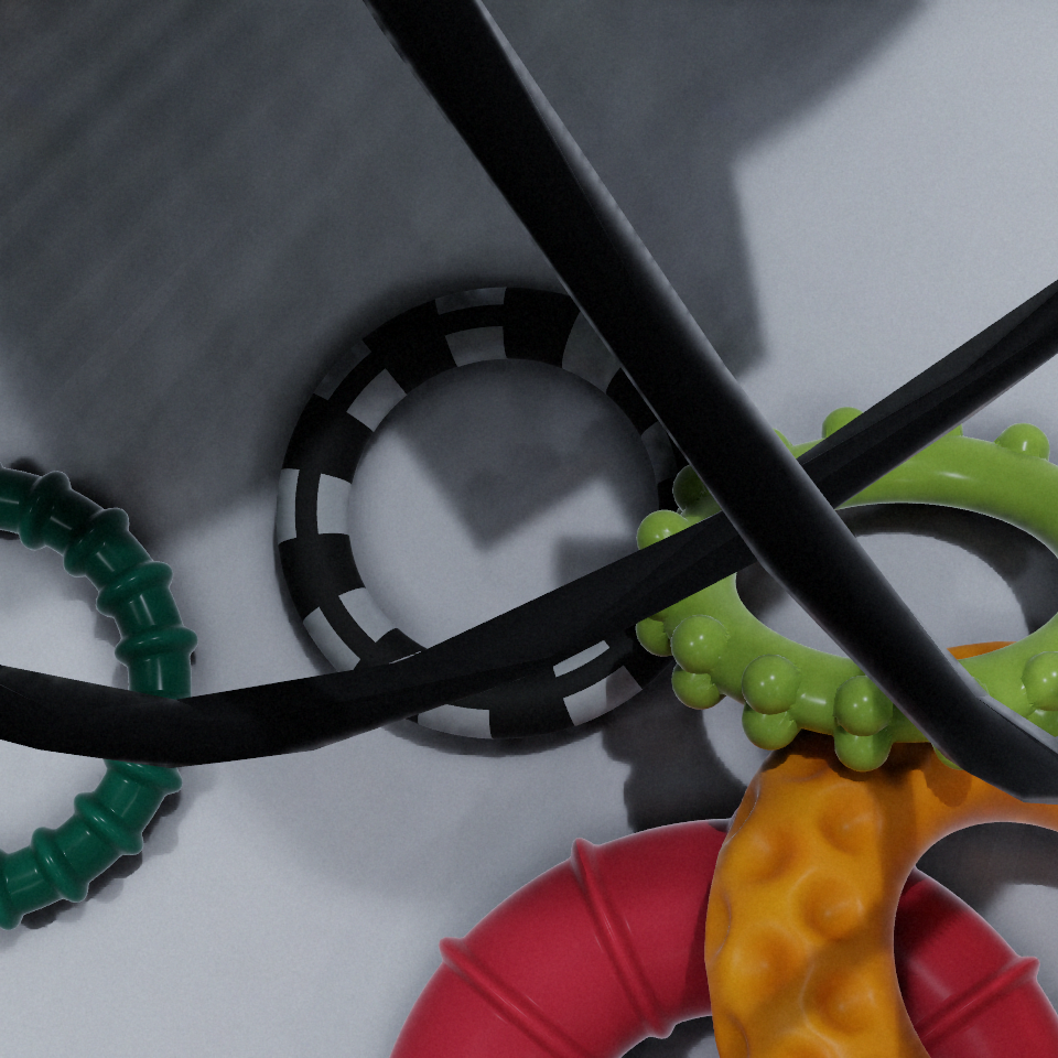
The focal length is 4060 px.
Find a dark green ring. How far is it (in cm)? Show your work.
Position in the image: (120, 596)
Endpoints: (24, 471), (191, 680)
Apparent size = √((191 − 24)² + (680 − 471)²) = 268 px
Physical size ≈ 3.6 cm
Distance = focal length × physical size ÷ apparent size = 4060 × 3.6 ÷ 268 = 54.5 cm
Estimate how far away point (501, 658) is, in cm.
30.8
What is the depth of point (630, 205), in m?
0.551
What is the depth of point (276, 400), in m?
0.551
